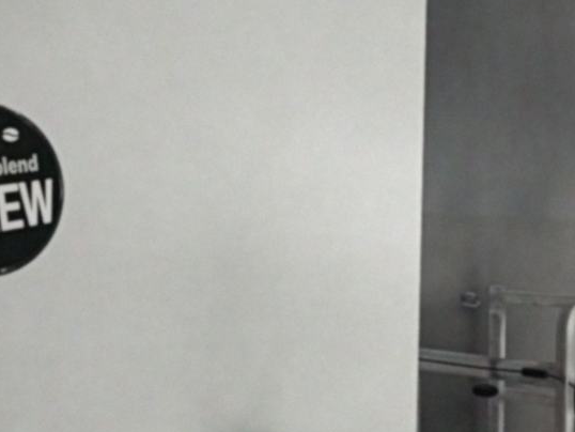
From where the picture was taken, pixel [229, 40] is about 43.2 centimetres away.
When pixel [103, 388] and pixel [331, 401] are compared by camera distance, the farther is pixel [331, 401].
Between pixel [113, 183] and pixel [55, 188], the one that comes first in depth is pixel [55, 188].
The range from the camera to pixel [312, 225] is 48.8 centimetres.
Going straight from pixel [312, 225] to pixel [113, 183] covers 14.5 centimetres.
